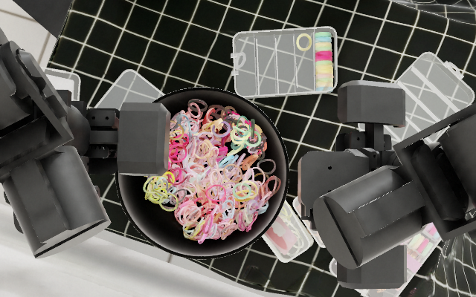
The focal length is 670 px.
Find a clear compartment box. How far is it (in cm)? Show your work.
Location: (291, 73)
Endpoints: (282, 29), (286, 95)
Size in pixels = √((286 - 282)² + (95 - 29)²) = 66 px
Real size ≈ 7.9 cm
Distance = focal length × real size / size in pixels = 670 × 7.9 / 66 = 80.2 cm
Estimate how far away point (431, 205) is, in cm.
46.6
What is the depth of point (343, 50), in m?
0.777
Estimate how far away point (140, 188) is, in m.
0.737
